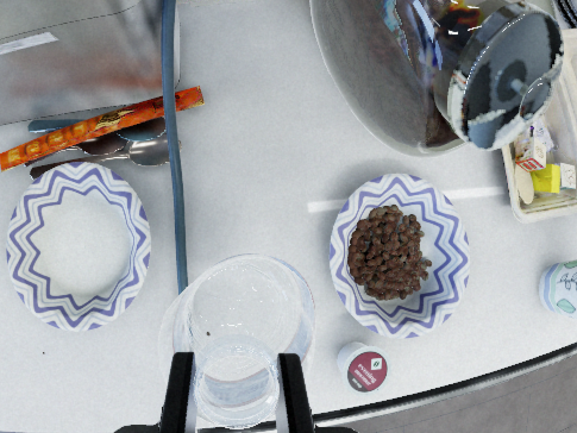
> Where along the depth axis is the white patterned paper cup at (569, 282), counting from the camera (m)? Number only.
0.365
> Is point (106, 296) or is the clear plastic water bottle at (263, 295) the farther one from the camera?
point (106, 296)
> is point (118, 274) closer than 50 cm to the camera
yes
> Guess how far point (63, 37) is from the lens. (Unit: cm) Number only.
22.0
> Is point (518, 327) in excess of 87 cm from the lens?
no
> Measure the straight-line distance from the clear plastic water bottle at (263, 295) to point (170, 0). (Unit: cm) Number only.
21.5
